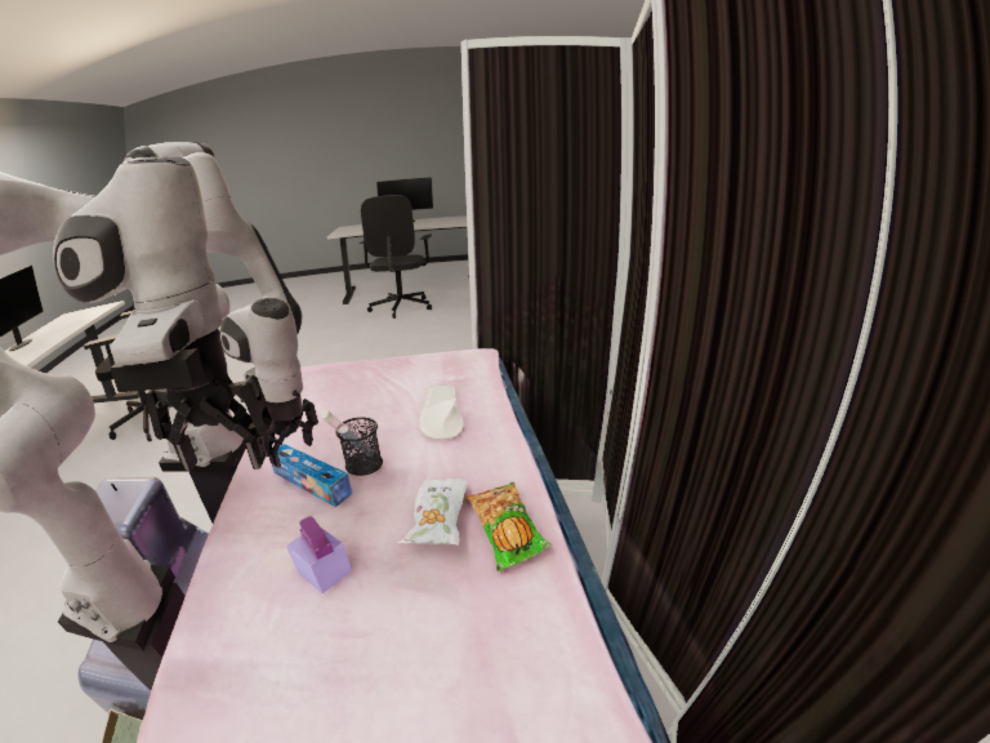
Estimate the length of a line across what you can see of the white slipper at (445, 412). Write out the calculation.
Actual size ≈ 9.8 cm
Edge pixels: (421, 412), (460, 412)
Size in the image = 460 - 421 = 39 px
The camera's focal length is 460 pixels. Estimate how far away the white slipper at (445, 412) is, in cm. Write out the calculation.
Depth = focal length * actual size / size in the image = 460 * 9.8 / 39 = 115.6 cm
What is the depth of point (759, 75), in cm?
52.4
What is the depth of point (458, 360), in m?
1.457
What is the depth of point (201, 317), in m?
0.364
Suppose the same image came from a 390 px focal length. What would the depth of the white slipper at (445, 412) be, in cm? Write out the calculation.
Depth = focal length * actual size / size in the image = 390 * 9.8 / 39 = 98.0 cm
